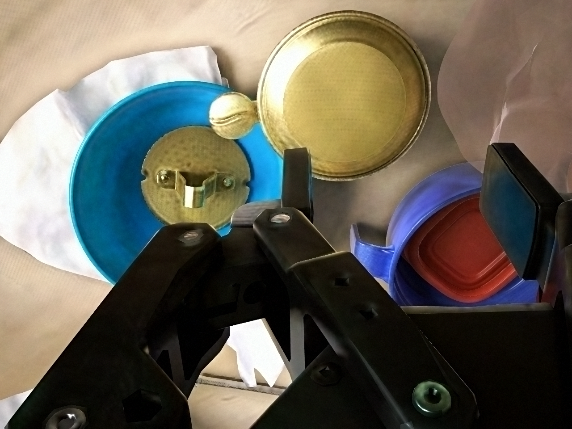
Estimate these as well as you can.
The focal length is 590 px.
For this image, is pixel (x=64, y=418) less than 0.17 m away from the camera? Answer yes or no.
yes

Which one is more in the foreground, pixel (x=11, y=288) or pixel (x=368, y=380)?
pixel (x=368, y=380)

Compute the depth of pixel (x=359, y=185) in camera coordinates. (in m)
0.337 m

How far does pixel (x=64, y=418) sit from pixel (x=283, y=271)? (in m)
0.045 m

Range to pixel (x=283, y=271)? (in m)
0.109 m

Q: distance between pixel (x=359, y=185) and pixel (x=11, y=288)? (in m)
0.228 m

